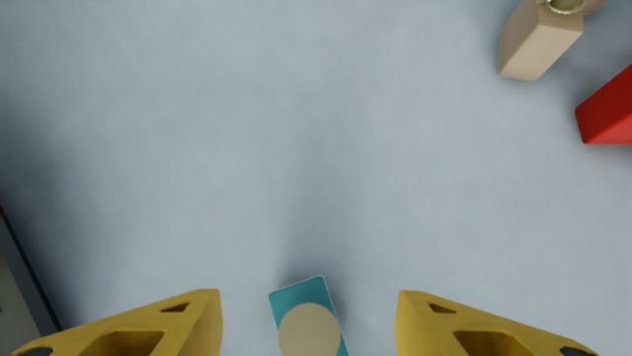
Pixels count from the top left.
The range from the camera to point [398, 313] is 0.090m.
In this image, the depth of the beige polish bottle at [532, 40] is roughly 0.180m.
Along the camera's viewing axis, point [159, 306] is 0.075m out.
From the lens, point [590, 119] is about 0.190m away.
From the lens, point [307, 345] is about 0.086m away.
